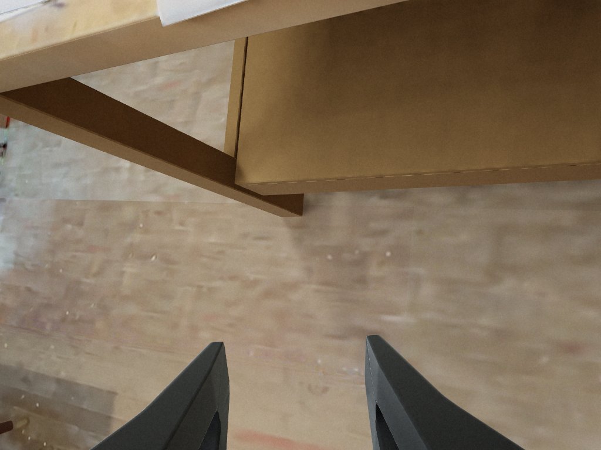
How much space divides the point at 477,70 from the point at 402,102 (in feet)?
0.397

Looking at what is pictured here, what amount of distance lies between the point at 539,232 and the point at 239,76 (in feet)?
2.123

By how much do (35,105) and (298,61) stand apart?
47.9cm

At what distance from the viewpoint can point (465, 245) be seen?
101.1 centimetres

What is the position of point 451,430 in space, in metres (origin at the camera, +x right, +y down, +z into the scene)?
(0.020, 0.028, 0.069)

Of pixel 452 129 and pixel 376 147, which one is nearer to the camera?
pixel 452 129

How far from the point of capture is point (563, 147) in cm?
70.1

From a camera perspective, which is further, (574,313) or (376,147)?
(574,313)

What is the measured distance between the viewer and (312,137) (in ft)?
2.937

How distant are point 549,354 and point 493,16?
58.1 centimetres

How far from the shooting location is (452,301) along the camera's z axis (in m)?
1.004

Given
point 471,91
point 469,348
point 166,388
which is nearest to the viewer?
point 166,388

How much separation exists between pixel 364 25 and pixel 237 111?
289mm

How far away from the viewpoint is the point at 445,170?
77.5cm

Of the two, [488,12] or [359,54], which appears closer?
[488,12]

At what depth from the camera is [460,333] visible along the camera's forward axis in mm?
987

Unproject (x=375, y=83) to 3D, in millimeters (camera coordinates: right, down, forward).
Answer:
(125, -236, 855)

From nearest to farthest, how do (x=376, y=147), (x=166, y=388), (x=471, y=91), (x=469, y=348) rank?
(x=166, y=388), (x=471, y=91), (x=376, y=147), (x=469, y=348)

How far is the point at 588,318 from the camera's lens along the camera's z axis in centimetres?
89.1

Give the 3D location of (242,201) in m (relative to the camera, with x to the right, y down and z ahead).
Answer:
(-0.122, -0.049, 1.074)

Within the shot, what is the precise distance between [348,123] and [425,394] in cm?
81.2

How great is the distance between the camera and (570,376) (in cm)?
88.9

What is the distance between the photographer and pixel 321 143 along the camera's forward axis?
884 mm
